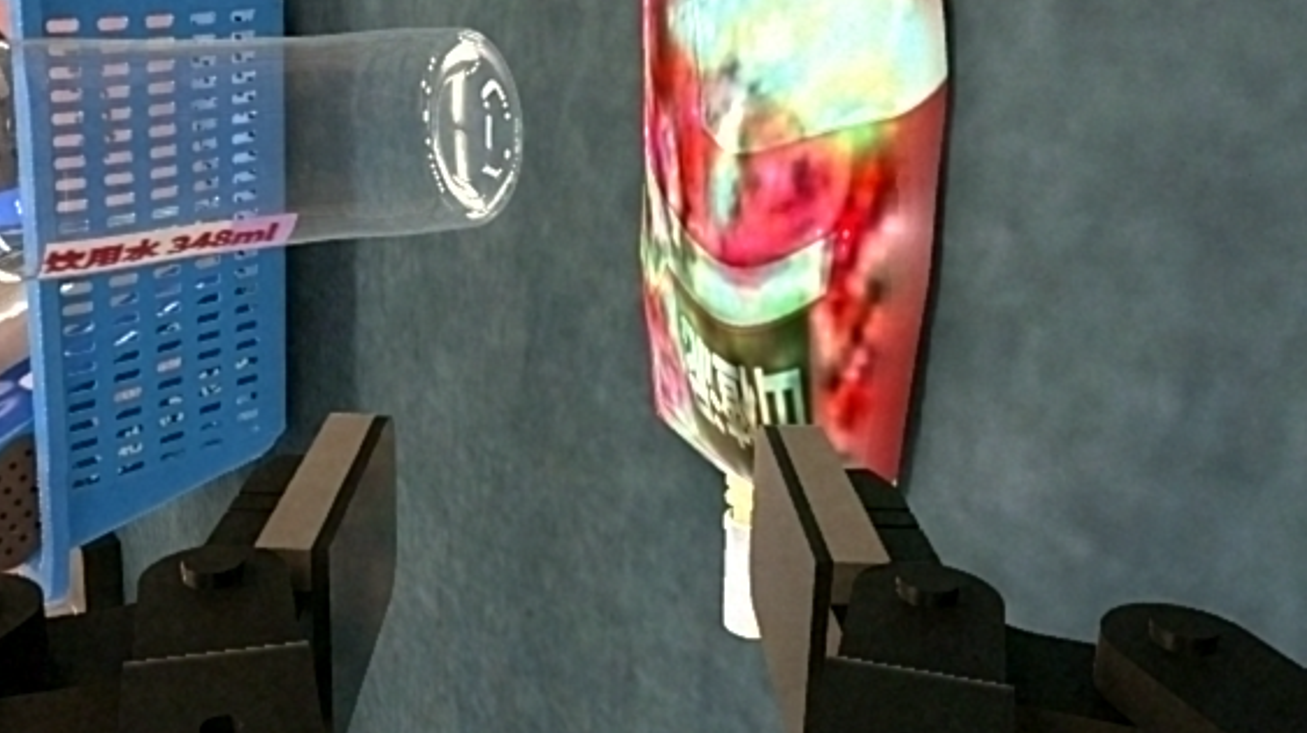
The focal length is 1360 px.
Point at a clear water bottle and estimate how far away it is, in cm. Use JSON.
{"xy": [244, 128], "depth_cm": 33.9}
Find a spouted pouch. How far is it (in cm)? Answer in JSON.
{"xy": [744, 189], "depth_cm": 28.2}
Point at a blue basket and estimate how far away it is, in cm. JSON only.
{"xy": [163, 481], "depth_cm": 51.6}
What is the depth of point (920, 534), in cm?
13.3
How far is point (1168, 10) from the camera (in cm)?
22.4
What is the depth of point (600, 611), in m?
0.39
